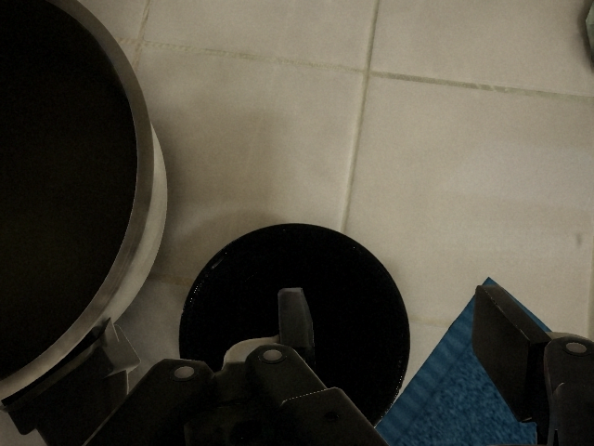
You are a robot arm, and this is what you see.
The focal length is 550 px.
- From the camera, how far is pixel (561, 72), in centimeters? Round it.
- Roughly 26 centimeters from the viewpoint.
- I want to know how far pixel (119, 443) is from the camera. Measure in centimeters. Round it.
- That's 9 centimeters.
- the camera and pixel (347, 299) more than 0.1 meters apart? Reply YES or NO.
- YES
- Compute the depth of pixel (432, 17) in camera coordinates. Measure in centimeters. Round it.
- Roughly 26 centimeters.
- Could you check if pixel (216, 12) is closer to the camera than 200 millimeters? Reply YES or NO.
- NO
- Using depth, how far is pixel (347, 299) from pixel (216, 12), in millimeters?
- About 153 millimeters, straight-line.
